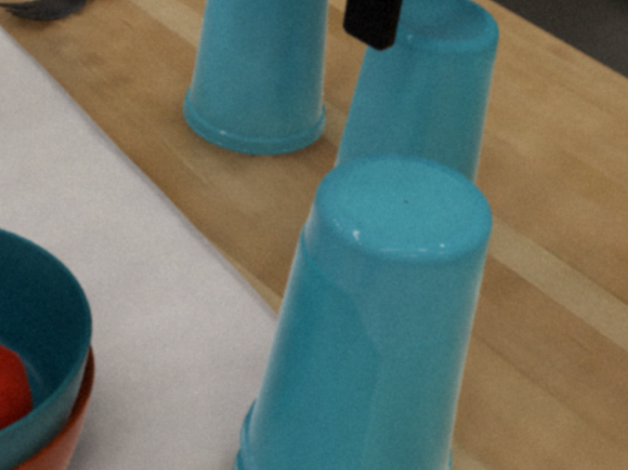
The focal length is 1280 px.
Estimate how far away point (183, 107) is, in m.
0.679
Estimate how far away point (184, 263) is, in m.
0.577
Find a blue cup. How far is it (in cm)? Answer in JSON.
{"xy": [236, 79], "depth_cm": 63.6}
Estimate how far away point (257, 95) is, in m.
0.639
